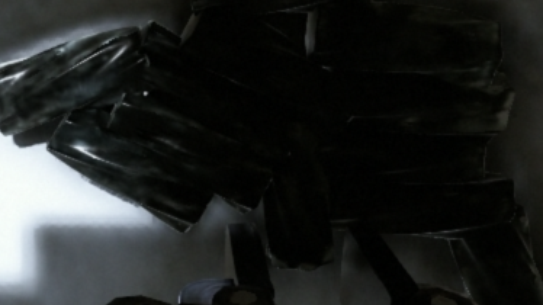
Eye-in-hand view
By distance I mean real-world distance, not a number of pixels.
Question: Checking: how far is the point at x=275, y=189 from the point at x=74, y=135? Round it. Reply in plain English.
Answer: Close to 0.05 m.

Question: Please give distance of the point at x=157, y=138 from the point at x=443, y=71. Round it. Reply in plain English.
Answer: Around 0.07 m, point to point.

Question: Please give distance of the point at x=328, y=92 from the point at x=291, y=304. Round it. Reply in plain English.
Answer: 0.07 m or so.

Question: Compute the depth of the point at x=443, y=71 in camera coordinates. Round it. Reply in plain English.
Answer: The point at x=443, y=71 sits about 0.16 m away.

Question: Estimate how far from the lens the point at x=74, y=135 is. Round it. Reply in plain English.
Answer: 0.15 m from the camera.

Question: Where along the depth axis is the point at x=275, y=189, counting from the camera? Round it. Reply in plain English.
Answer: It's roughly 0.17 m from the lens.

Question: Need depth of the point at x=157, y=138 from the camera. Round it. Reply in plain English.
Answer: Roughly 0.15 m.

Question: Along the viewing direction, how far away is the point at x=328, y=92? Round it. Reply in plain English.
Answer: Close to 0.16 m.

